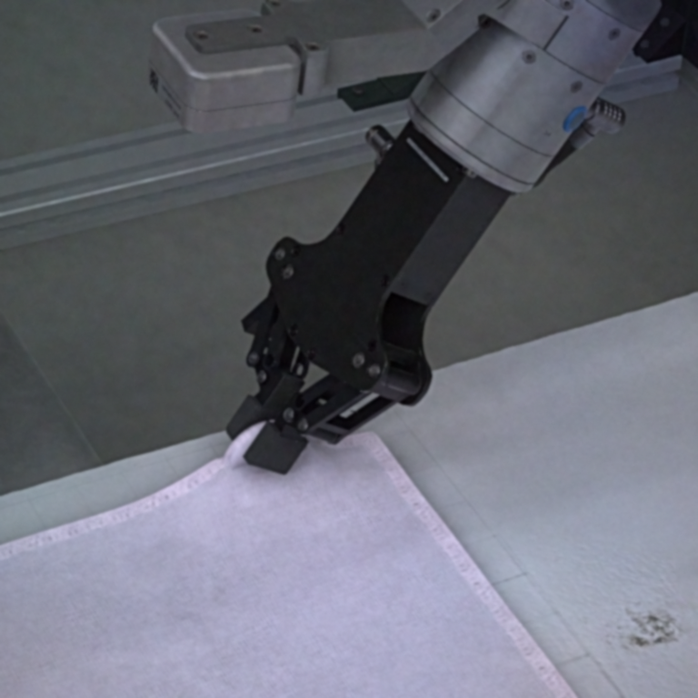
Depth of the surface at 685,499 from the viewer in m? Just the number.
0.979

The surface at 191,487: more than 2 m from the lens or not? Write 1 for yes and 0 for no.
0

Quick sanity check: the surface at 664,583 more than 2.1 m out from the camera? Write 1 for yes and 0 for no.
0

